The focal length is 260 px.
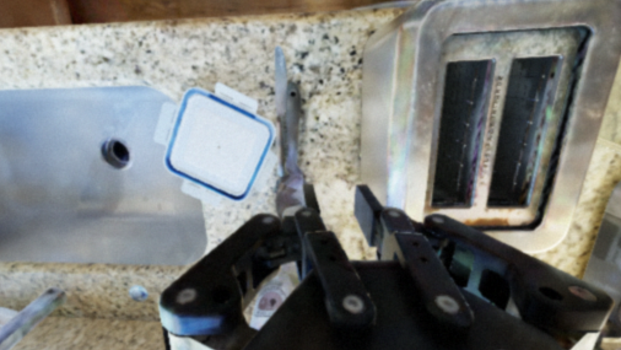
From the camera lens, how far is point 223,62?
406 mm

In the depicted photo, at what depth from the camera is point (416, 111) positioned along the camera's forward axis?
0.779 feet

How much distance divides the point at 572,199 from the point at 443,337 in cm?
28.9

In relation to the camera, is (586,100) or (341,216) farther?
(341,216)

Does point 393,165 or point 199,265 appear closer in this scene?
point 199,265

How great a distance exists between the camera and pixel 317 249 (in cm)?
9.2

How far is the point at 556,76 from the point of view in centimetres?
24.0

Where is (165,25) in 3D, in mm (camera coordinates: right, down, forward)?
(-234, -240, 387)

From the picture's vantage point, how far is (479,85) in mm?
266

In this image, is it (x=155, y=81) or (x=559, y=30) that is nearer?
(x=559, y=30)

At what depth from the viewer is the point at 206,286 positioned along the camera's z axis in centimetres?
7.9

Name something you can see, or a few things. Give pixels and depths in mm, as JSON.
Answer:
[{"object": "dinner knife", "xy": [280, 147], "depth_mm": 450}, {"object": "container lid", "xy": [227, 168], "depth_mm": 471}]

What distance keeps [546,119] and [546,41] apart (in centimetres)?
6.9

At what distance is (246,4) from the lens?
114.8cm

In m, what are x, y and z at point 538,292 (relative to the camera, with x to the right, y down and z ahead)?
(0.068, 0.035, 0.086)

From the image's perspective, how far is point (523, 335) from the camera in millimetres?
75

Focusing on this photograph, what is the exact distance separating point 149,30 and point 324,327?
49.5 cm

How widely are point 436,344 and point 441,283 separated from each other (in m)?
0.017
